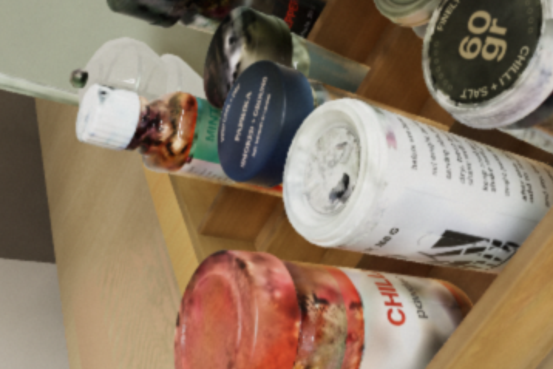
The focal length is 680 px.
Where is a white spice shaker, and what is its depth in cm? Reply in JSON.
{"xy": [408, 165], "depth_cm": 21.3}
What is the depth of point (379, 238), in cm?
21.5
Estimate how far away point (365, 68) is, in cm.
36.7
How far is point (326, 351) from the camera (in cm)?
23.7
